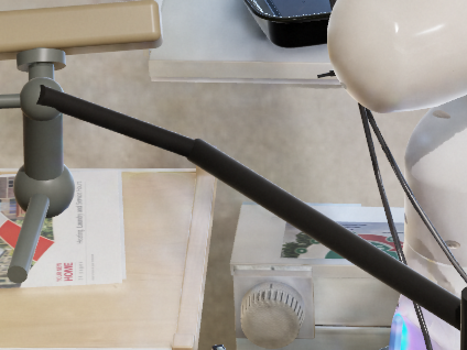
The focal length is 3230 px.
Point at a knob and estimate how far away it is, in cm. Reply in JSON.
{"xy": [268, 327], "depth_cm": 320.3}
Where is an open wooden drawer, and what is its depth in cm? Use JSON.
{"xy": [112, 316], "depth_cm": 296.0}
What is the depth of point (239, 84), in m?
3.254
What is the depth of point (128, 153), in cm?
330.3
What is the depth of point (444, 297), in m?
2.094
